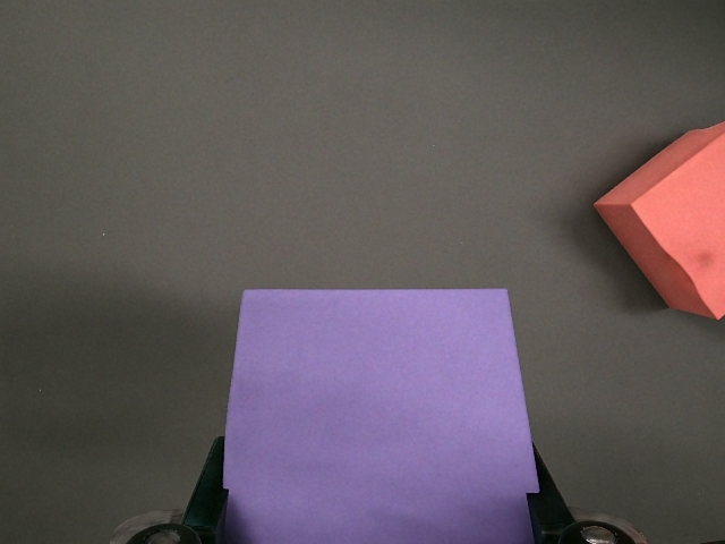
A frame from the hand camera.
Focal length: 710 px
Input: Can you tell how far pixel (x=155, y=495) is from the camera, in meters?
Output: 0.360m
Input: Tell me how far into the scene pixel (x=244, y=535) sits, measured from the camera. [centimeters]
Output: 12.9cm
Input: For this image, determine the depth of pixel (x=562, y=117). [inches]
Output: 13.6in
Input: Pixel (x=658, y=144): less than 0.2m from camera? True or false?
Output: false
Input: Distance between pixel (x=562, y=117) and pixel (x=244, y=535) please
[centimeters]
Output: 27.7cm
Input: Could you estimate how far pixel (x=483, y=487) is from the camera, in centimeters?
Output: 13.4cm
